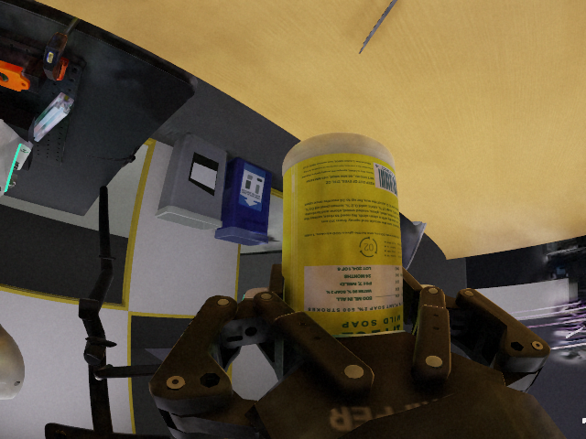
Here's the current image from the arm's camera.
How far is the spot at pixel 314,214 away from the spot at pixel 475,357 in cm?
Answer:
10.5 centimeters
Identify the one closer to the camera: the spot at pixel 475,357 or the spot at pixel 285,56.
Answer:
the spot at pixel 475,357
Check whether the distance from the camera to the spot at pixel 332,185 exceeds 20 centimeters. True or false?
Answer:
false
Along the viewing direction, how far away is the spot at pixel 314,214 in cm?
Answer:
12.8 centimeters
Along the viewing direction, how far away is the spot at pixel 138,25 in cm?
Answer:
18.2 centimeters
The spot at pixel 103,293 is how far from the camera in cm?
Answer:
33.4 centimeters
